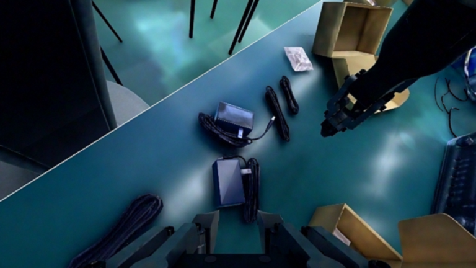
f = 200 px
Input: Which side of the fingers is the black cable at (290,107) on, and how far over?
[1] right 10 centimeters
[2] left 10 centimeters
Output: [1]
Input: In the gripper's frame of reference, is the power adapter at (230,168) up or down from the jaws' axis, and how much?
[1] up 3 centimeters
[2] down 3 centimeters
Output: [1]
Input: Project the fingertip-to-black cable at (290,107) vector onto the approach axis: how long is it?
[1] 30 centimeters
[2] 19 centimeters
[3] 45 centimeters
[4] 69 centimeters
Output: [2]
Input: Please report the distance between the fingertips and the point at (196,194).
[1] 18 centimeters
[2] 11 centimeters
[3] 6 centimeters
Output: [2]
